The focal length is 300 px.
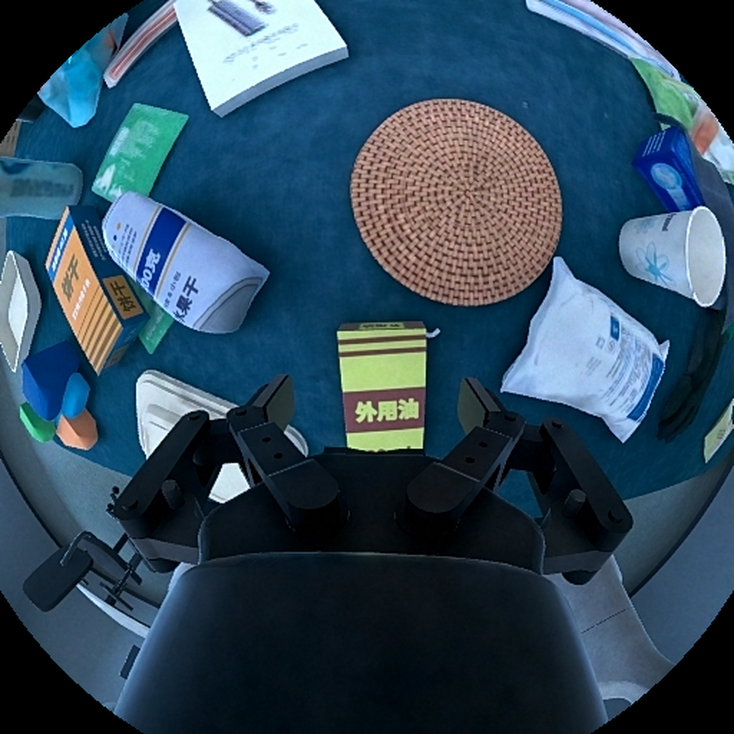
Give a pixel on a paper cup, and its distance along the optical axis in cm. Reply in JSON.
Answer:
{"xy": [674, 248], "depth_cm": 10.9}

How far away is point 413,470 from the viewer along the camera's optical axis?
3.03 inches

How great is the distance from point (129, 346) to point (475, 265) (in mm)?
315

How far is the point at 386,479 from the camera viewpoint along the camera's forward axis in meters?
0.07

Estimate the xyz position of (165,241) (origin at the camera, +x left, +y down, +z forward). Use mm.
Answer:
(123, -77, 141)

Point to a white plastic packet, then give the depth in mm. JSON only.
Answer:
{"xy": [572, 337], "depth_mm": 180}

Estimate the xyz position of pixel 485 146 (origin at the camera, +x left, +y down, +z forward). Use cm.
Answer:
(-8.2, -15.3, 15.5)

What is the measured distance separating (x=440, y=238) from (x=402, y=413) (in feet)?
0.41

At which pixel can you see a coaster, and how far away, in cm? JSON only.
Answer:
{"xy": [473, 204], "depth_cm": 17.1}

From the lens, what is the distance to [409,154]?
0.16 meters

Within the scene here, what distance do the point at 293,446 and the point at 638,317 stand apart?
310 mm

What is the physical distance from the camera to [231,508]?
6.1cm

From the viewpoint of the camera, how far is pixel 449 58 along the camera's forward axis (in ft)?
0.43

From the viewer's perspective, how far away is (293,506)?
0.05 meters

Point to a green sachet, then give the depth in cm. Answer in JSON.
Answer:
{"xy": [152, 138], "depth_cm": 15.2}

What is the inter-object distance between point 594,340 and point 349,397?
7.45 inches

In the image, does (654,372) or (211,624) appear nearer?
(211,624)

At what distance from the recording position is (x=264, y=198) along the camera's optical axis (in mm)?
182

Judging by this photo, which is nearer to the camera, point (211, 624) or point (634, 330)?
point (211, 624)

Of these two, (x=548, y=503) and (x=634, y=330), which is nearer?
(x=548, y=503)

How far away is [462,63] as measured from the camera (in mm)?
132
